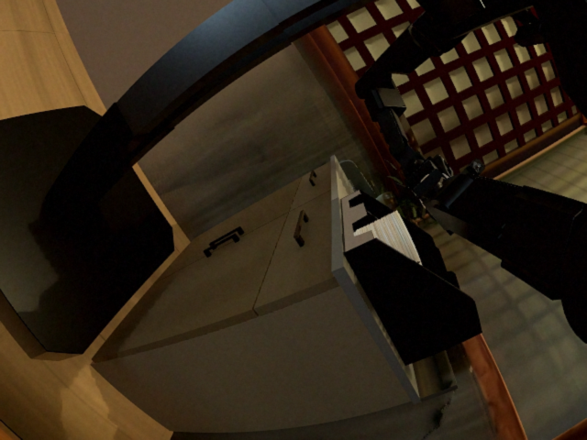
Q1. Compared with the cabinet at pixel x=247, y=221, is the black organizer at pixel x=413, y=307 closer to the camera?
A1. yes

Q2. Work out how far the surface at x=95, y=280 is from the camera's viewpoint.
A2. approximately 56.0 centimetres

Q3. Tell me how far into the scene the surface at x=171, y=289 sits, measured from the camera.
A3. approximately 74.8 centimetres

